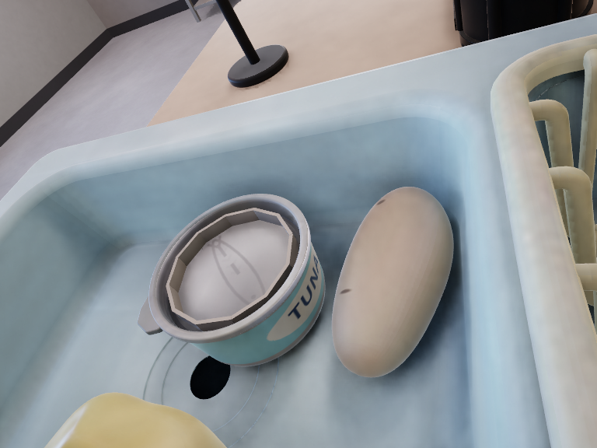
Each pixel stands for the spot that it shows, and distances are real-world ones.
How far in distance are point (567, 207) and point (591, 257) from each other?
2.1 centimetres

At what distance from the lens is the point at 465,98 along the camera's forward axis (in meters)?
0.127

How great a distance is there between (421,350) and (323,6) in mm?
488

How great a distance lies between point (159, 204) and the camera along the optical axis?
210 millimetres

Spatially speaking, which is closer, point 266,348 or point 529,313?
point 529,313

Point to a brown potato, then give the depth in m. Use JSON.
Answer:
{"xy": [413, 230], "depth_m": 0.129}

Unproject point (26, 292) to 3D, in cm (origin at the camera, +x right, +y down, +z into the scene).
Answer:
(-13.2, 3.3, 19.9)

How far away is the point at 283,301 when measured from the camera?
0.131m

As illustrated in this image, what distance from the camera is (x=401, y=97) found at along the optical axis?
14.1cm

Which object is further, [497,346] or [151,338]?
[151,338]

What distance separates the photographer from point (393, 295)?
11.9cm

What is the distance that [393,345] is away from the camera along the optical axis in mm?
117

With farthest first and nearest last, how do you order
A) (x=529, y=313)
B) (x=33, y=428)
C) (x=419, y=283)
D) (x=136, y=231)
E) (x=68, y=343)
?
(x=136, y=231)
(x=68, y=343)
(x=33, y=428)
(x=419, y=283)
(x=529, y=313)

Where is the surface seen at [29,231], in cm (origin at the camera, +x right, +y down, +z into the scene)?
(-13.4, 0.4, 20.5)

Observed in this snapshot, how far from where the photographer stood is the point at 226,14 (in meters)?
0.406

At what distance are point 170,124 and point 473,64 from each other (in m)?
0.134

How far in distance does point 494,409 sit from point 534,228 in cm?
3.5

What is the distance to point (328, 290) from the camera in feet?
0.547
